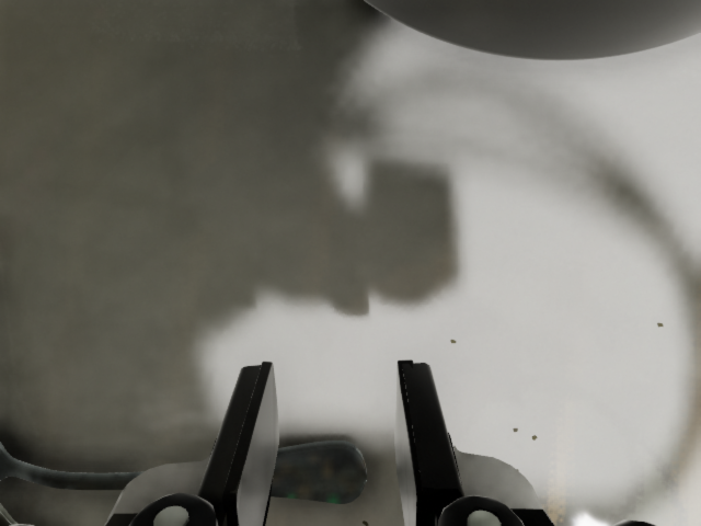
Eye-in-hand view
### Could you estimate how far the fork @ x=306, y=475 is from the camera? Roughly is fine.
16 cm

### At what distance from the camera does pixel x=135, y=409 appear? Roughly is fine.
17 cm

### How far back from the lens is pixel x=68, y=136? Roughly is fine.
17 cm

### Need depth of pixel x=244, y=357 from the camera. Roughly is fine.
17 cm

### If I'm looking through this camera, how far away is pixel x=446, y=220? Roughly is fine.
16 cm

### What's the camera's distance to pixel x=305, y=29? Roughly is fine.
16 cm

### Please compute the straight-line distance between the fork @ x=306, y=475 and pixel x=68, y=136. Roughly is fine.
13 cm

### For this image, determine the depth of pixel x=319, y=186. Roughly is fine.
16 cm

